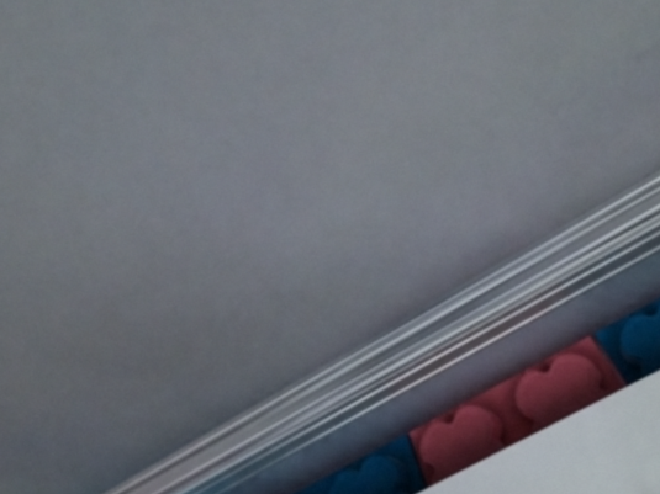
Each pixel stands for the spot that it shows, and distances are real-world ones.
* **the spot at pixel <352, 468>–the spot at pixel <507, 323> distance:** 14.6 inches
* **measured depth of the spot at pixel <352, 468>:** 33.3 inches
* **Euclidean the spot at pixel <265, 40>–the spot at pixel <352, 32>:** 2.3 inches
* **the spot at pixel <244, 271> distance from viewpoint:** 21.9 inches
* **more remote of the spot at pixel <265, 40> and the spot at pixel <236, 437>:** The spot at pixel <236, 437>
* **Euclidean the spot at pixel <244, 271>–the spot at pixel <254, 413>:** 10.2 inches
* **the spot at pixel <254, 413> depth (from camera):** 28.8 inches
